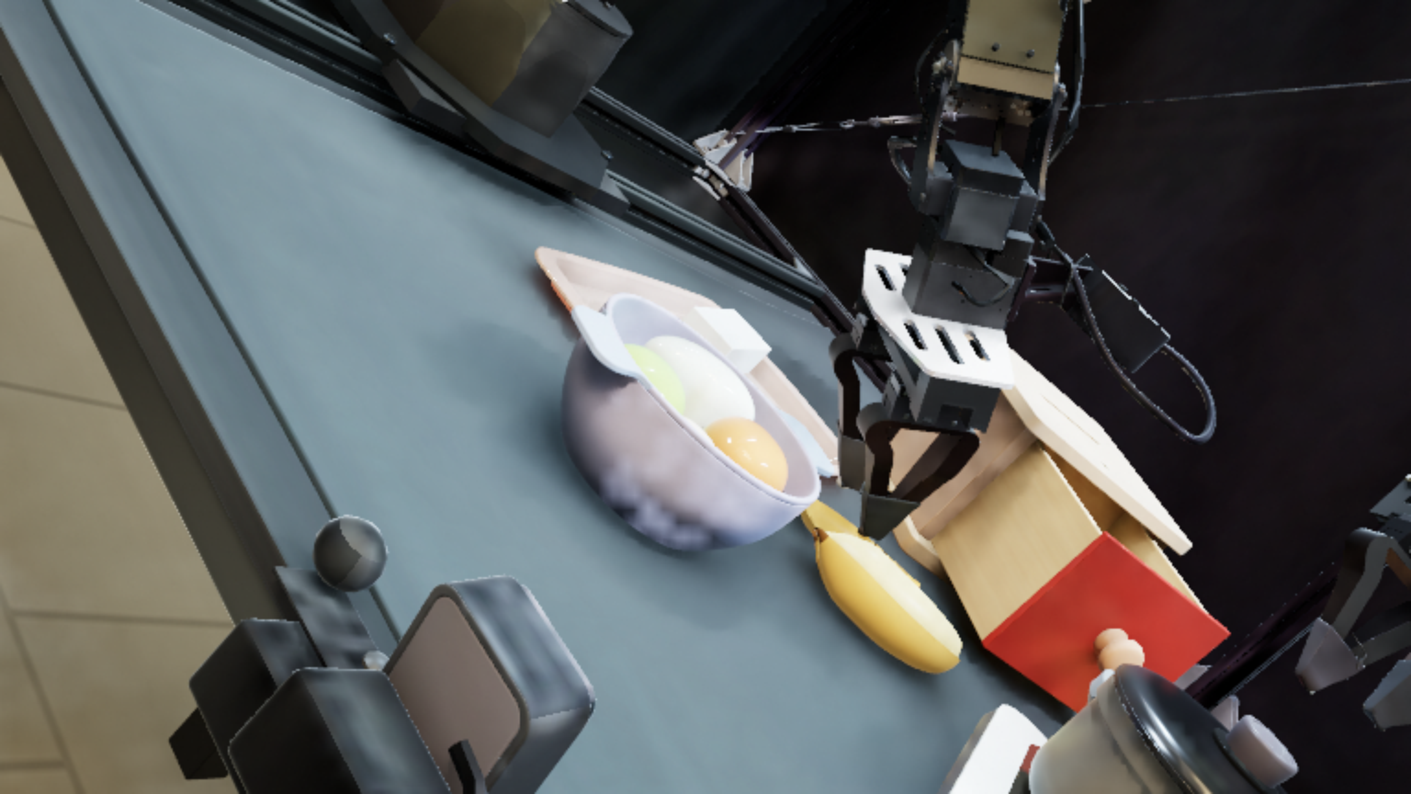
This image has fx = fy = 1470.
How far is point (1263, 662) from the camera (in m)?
0.97
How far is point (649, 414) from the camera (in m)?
0.56
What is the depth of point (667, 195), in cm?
113.2
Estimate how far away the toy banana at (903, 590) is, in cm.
70.7
